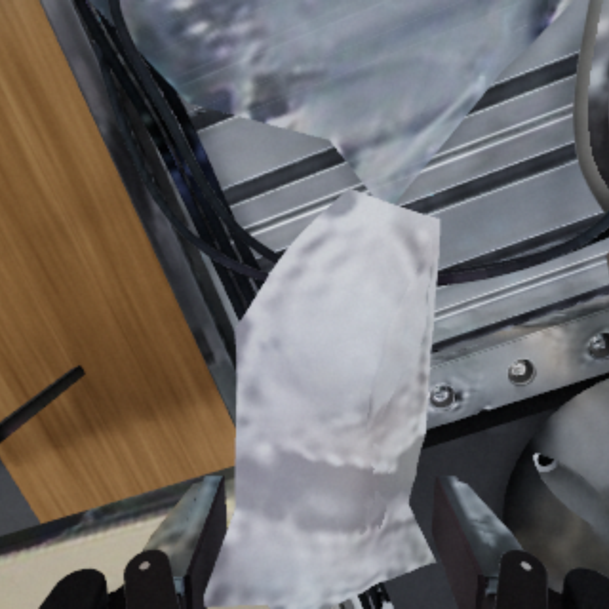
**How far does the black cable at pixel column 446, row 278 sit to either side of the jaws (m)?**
0.050 right

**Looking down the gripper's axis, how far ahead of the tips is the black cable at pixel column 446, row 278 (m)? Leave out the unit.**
0.057

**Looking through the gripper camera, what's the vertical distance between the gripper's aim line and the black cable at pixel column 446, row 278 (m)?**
0.058 up

